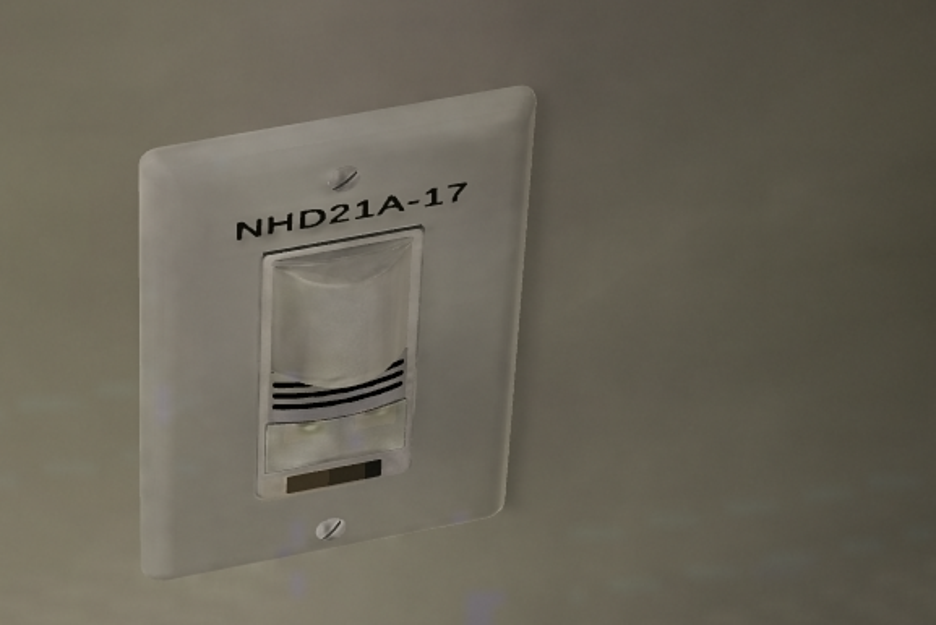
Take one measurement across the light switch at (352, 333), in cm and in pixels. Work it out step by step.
True size ~ 7.9 cm
Edge pixels: (139, 333), (517, 333)
Size in the image = 517 - 139 = 378 px
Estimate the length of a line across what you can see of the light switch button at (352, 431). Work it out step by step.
True size ~ 2.9 cm
Edge pixels: (266, 448), (405, 422)
Size in the image = sqrt((405 - 266)**2 + (448 - 422)**2) = 141 px
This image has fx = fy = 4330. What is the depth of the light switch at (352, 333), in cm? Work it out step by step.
Depth = focal length * true size / size in the image = 4330 * 7.9 / 378 = 90.5 cm
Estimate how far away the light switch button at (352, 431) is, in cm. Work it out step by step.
Depth = focal length * true size / size in the image = 4330 * 2.9 / 141 = 89.1 cm
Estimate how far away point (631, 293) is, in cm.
87.8
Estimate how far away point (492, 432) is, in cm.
88.6
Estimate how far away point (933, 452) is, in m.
0.939
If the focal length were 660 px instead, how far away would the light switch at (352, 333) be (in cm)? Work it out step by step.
Depth = focal length * true size / size in the image = 660 * 7.9 / 378 = 13.8 cm
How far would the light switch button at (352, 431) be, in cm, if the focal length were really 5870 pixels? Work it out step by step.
Depth = focal length * true size / size in the image = 5870 * 2.9 / 141 = 120.7 cm
